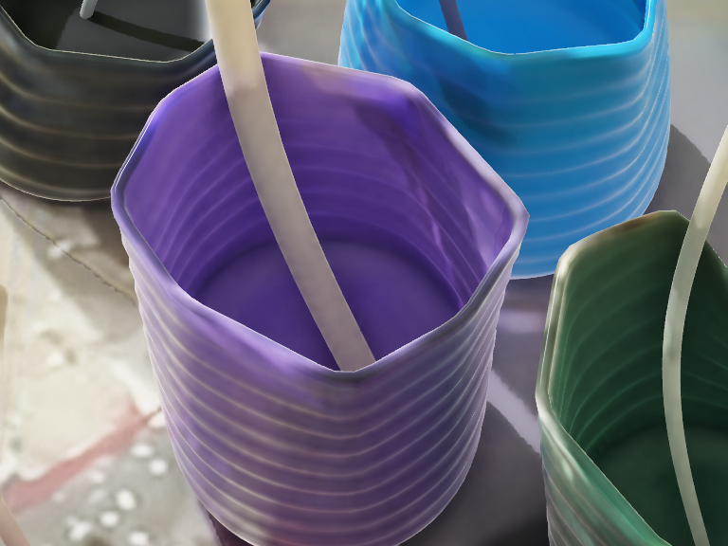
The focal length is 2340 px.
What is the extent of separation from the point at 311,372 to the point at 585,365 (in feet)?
0.242

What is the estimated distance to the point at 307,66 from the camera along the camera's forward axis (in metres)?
0.488

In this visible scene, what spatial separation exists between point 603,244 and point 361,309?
3.35 inches

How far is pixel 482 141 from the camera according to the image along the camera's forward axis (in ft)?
1.708

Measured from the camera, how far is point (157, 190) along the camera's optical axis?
0.482m

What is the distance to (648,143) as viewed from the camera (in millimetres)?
552

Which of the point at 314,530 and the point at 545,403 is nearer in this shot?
the point at 545,403

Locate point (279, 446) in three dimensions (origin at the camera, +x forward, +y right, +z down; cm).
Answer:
(48.9, -1.8, 3.6)

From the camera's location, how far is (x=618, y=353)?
1.666ft

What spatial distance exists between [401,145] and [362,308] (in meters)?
0.049

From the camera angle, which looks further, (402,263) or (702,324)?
(402,263)

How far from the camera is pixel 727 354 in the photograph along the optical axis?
1.666 feet

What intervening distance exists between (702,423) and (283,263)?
104mm

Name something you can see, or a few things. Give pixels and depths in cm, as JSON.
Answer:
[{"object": "cream stirring stick", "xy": [687, 251], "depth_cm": 46.9}]

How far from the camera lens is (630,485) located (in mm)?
532

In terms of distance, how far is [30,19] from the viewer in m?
0.585

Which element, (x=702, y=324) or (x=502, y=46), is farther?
(x=502, y=46)

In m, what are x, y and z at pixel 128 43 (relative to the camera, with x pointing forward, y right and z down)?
(0.582, -0.059, -0.057)
